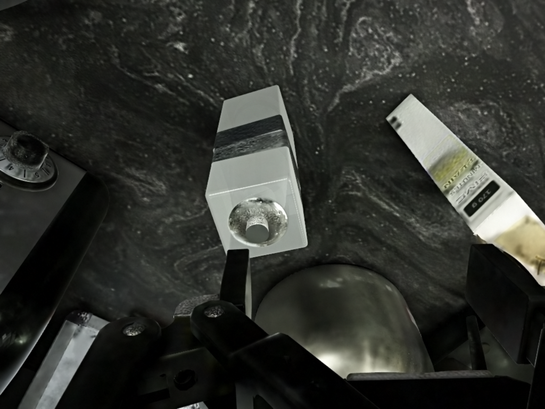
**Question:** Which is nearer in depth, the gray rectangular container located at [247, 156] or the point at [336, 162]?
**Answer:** the gray rectangular container located at [247, 156]

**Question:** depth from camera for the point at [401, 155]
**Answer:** 394 mm

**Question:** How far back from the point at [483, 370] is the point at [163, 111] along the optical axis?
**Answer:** 273 mm

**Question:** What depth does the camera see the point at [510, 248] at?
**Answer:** 240 mm

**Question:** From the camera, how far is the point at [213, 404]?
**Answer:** 116 mm

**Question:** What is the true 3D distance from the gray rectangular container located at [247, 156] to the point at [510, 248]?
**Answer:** 146 mm

